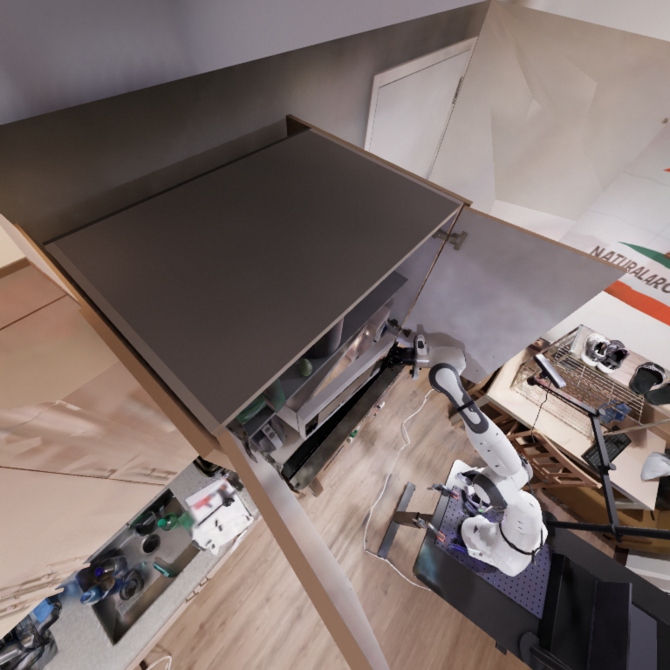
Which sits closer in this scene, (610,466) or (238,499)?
(610,466)

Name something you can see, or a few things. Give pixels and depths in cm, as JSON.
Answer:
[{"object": "metal shoe rack", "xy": [625, 376], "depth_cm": 166.2}, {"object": "black sneaker", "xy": [614, 354], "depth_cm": 171.2}, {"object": "cabinet door", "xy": [276, 510], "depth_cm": 36.0}, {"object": "black flip flop", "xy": [654, 375], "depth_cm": 164.8}]

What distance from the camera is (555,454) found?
1.940 meters

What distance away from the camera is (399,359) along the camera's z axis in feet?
3.686

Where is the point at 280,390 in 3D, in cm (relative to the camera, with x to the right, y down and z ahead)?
(-13.0, 13.2, 65.9)

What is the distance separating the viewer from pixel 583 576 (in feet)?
4.150

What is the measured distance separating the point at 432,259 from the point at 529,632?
1.666 metres

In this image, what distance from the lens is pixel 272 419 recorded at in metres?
0.938

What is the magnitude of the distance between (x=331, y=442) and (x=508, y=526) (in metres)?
0.697

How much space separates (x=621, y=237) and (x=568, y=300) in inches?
64.09

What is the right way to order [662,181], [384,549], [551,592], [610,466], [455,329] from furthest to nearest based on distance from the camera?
[384,549] → [662,181] → [551,592] → [610,466] → [455,329]

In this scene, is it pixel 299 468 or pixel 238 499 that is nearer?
pixel 299 468

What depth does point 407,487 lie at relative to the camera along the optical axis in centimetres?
248.9

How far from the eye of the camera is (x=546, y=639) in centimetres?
116.6

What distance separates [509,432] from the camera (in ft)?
7.937

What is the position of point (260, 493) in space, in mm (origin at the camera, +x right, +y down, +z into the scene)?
(-100, 211, 368)

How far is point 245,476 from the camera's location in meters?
0.377

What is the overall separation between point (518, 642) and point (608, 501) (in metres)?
0.724
